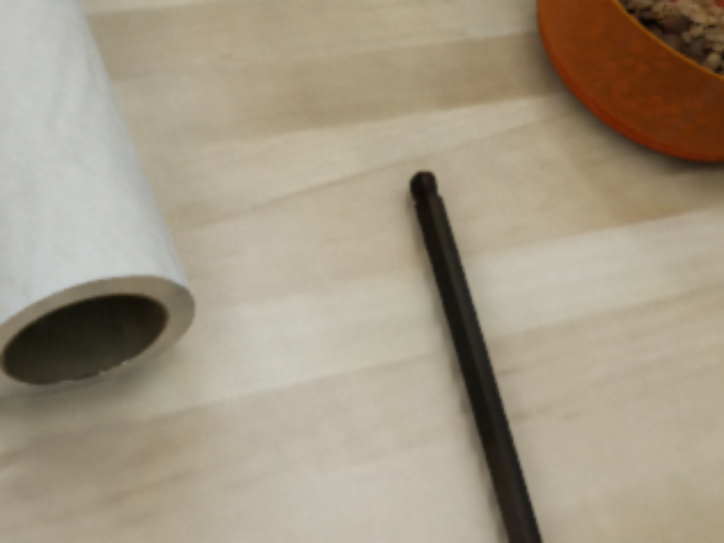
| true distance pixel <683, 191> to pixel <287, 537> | 18.7 centimeters |
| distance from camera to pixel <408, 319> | 34.8 centimeters |
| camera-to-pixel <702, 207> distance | 40.8 centimeters |
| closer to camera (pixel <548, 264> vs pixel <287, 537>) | Pixel <287, 537> |
